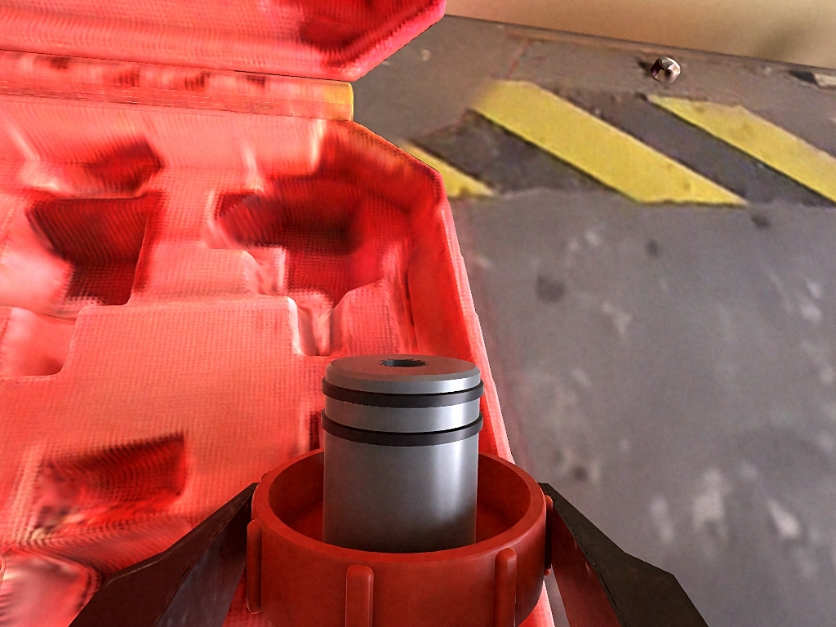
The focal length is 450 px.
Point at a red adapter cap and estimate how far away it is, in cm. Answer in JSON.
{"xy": [413, 539], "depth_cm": 8.1}
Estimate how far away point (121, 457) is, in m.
0.116
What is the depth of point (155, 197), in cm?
15.7
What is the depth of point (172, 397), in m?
0.121
